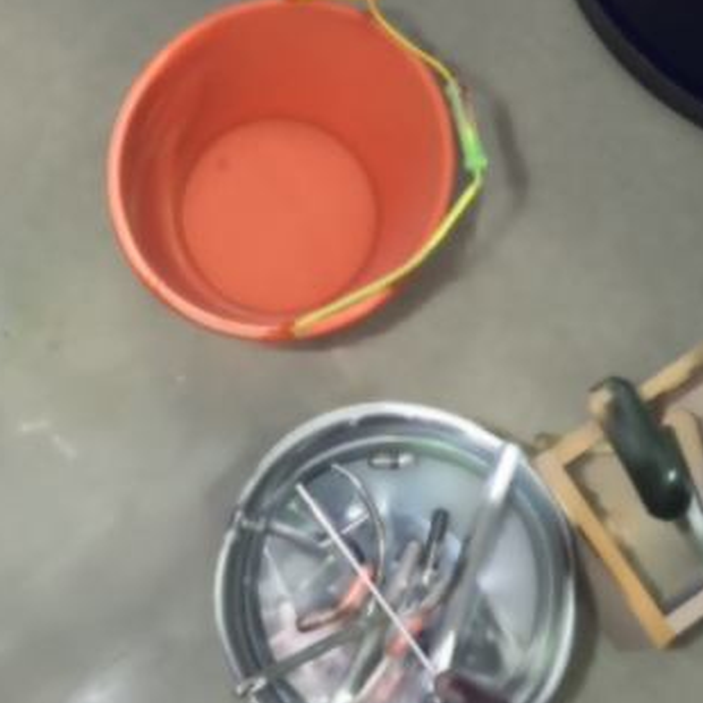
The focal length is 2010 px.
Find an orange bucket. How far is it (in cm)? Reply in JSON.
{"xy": [295, 214], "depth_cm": 193.8}
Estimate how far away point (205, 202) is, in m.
1.939
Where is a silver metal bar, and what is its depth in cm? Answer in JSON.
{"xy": [497, 493], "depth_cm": 169.6}
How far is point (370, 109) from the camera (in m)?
1.876
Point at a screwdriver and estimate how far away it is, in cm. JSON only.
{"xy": [452, 692], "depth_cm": 165.4}
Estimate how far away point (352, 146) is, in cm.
194.5
